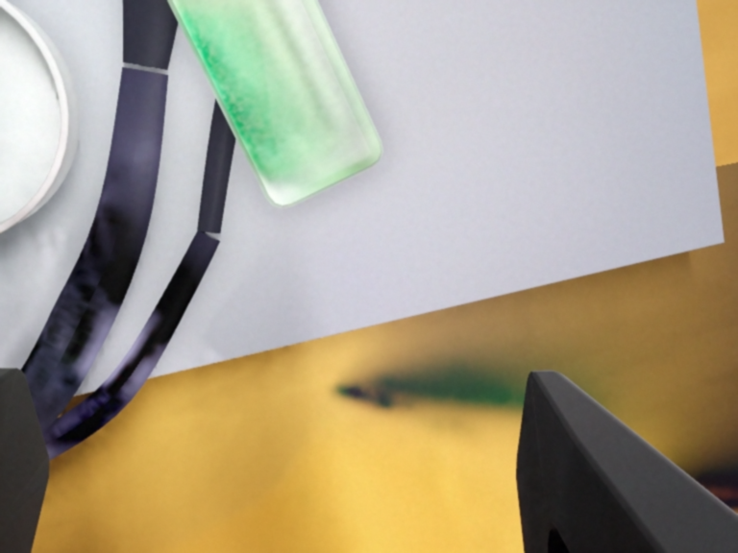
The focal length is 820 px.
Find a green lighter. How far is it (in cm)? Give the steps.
Location: (304, 139)
Edge pixels: (221, 108), (340, 50)
Size in pixels = √((340 − 221)² + (108 − 50)²) = 132 px
Physical size ≈ 2.6 cm
Distance from the camera = focal length × physical size / size in pixels = 820 × 2.6 / 132 = 16.2 cm
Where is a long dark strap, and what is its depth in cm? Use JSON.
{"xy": [119, 251], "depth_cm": 17.2}
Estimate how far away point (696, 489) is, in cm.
5.4
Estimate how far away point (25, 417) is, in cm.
8.0
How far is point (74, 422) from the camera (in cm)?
17.9
